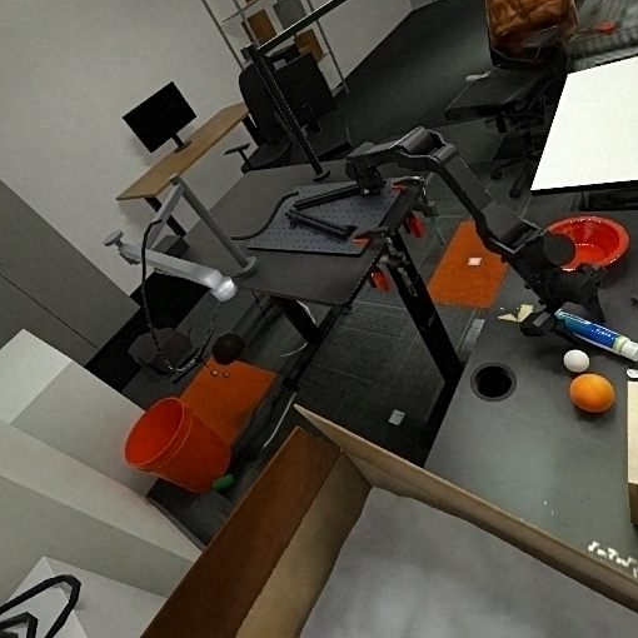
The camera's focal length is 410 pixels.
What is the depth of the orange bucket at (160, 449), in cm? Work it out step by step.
Actual span ~ 46.6 cm
Opposite edges: (136, 422), (227, 468)
Span in pixels = sqrt((227 - 136)**2 + (468 - 422)**2) = 102 px
Distance = focal length * actual span / span in pixels = 410 * 46.6 / 102 = 187.3 cm
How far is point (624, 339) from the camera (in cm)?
71.9
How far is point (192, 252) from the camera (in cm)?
148.0
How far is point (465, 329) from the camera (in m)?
1.837
